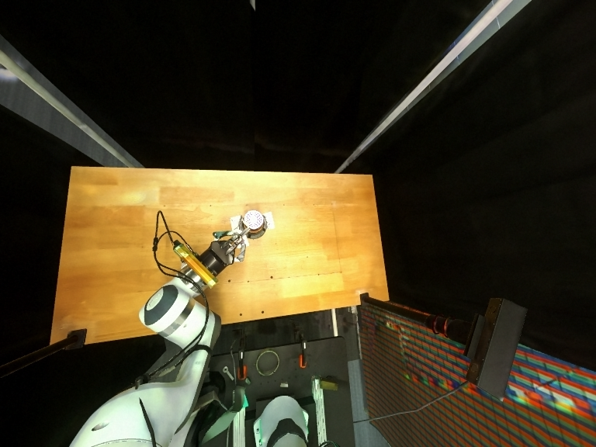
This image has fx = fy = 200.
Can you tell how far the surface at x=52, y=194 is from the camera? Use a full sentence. The estimated depth of the surface at x=52, y=194 from the camera is 67.2 centimeters.
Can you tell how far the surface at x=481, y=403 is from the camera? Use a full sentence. The estimated depth of the surface at x=481, y=403 from the camera is 76.8 centimeters.
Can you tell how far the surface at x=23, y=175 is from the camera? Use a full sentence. The estimated depth of the surface at x=23, y=175 from the camera is 59.2 centimeters.
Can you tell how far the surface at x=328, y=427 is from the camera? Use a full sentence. The estimated depth of the surface at x=328, y=427 from the camera is 75.2 centimeters.
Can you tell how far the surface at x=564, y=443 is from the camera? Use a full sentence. The estimated depth of the surface at x=564, y=443 from the camera is 56.9 centimeters.
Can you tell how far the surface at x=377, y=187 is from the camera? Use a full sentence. The estimated depth of the surface at x=377, y=187 from the camera is 98.5 centimeters.
